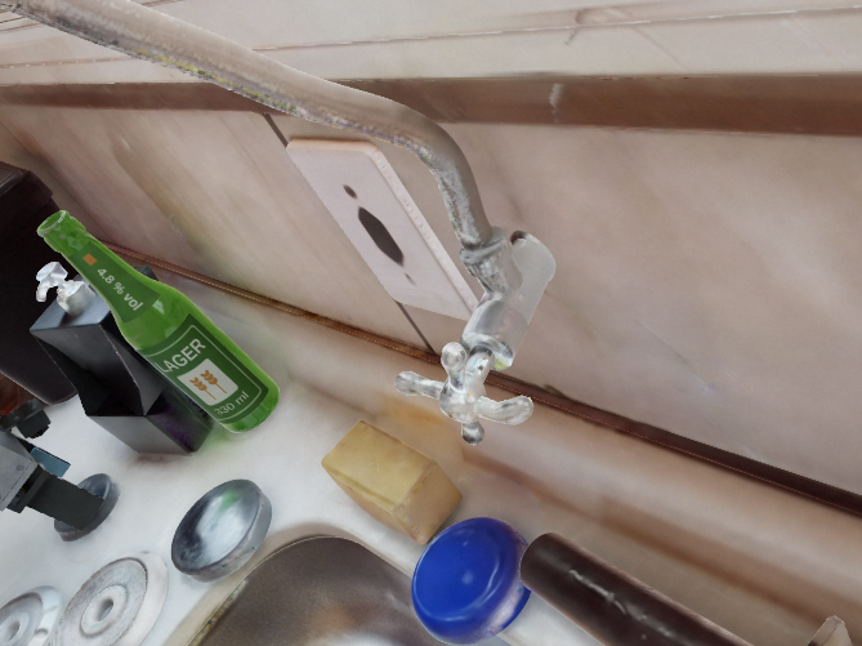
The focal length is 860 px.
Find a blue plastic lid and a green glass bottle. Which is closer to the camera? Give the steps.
Blue plastic lid: pixel (458, 573), depth ~ 52.0 cm
Green glass bottle: pixel (152, 315), depth ~ 66.8 cm
Compare the depths: 52.0 < 66.8
Closer to the camera: blue plastic lid
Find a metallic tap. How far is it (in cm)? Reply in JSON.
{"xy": [512, 280], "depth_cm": 36.6}
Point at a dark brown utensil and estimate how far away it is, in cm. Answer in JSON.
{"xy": [664, 645], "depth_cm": 40.8}
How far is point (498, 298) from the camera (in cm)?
36.7
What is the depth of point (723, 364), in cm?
36.6
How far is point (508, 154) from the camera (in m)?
0.350
